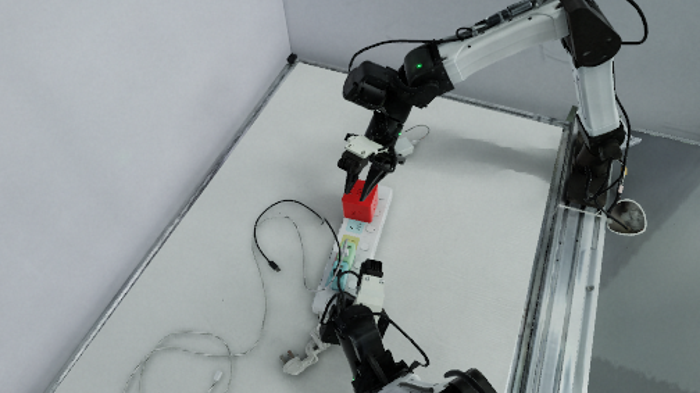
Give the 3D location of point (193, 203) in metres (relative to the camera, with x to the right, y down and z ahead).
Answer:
(-0.352, 0.015, 1.054)

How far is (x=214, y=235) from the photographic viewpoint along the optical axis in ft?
3.221

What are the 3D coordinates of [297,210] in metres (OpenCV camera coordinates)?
(-0.113, 0.030, 1.011)

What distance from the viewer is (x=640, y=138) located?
3.594 ft

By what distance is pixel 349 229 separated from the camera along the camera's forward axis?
3.100ft

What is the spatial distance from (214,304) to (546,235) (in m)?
0.674

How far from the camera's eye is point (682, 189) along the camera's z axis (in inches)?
39.72

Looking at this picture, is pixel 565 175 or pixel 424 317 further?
pixel 565 175

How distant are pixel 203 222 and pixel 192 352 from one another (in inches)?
10.85

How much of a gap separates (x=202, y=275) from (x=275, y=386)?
10.47 inches

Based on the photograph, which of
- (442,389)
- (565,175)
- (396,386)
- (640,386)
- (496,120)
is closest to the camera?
(442,389)

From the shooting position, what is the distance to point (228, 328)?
0.865 m

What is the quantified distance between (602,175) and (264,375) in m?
0.772

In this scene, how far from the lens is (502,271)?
0.913 meters

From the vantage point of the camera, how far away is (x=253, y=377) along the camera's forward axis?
32.03 inches

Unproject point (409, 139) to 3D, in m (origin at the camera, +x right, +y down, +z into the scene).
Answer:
(0.139, -0.135, 1.118)

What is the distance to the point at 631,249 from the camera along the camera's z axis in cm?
93.2

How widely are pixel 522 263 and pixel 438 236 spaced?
0.547ft

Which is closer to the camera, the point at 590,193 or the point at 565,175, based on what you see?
the point at 590,193

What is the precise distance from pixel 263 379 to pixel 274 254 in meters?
0.240

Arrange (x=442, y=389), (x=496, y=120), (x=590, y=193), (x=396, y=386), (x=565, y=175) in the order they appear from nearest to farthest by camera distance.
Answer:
(x=442, y=389) < (x=396, y=386) < (x=590, y=193) < (x=565, y=175) < (x=496, y=120)

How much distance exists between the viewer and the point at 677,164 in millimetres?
1048

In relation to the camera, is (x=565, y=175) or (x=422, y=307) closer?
(x=422, y=307)
